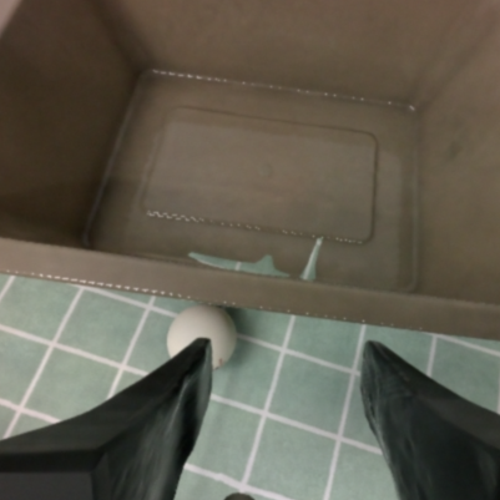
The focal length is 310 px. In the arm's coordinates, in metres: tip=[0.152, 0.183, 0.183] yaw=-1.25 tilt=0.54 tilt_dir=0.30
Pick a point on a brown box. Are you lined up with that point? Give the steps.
Brown box: at (420, 190)
Going straight down, the gripper lands at: (283, 356)
Offset right in the picture ≈ 0.103 m
Offset up in the picture ≈ 0.124 m
Picture right, in the arm's axes = (cos(yaw), sin(yaw)) = (cos(-1.25), sin(-1.25)) = (0.315, -0.949)
Picture up, in the arm's axes = (-sin(yaw), cos(yaw)) = (0.949, 0.315)
Move = offset right × picture right + offset up × picture up = 0.103 × (0.315, -0.949) + 0.124 × (0.949, 0.315) = (0.150, -0.059) m
Target = tip + move = (0.152, 0.183) + (0.150, -0.059) = (0.302, 0.124) m
Distance to move = √(0.150² + (-0.059)²) = 0.161 m
Lined up (within 0.02 m)? 0.161 ≥ 0.02, so no
